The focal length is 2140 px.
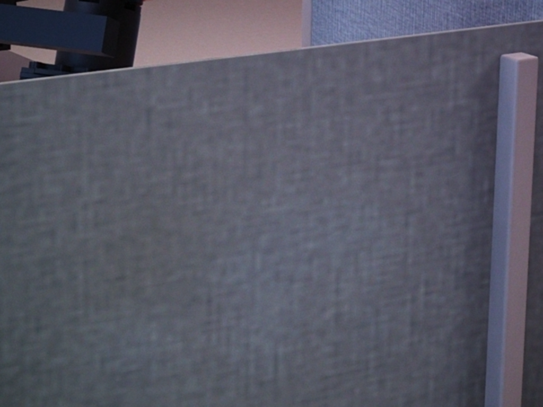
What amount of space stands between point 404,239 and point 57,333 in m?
0.266

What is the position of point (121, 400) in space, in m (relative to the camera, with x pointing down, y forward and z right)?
(0.127, 1.374, -0.096)

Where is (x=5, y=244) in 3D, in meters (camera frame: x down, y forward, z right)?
(0.025, 1.300, -0.162)

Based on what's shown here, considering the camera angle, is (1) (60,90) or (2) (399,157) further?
(2) (399,157)

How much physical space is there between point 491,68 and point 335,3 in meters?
0.628

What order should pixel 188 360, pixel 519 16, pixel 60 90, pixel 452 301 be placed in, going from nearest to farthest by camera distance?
pixel 60 90
pixel 188 360
pixel 452 301
pixel 519 16

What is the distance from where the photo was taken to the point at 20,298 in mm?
1315

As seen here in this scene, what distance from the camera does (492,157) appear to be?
149.0 cm

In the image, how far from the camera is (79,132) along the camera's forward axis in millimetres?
1309

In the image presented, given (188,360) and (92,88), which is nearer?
(92,88)

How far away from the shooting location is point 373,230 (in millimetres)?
1450

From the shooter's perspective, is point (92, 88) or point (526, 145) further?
point (526, 145)

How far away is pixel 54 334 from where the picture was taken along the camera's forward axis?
1.335 meters

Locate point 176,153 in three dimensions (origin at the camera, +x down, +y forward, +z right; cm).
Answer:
(-3.1, 135.0, -6.0)

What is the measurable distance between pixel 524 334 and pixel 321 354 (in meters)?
0.161

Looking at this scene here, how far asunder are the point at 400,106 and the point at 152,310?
221mm

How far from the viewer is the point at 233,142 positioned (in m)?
1.371

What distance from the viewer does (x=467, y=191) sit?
1.486 m

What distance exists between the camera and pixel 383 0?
196.9 cm

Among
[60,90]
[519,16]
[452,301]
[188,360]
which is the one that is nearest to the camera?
[60,90]

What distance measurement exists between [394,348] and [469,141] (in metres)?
0.153

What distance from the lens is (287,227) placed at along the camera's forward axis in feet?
4.628

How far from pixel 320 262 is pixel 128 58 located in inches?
9.14
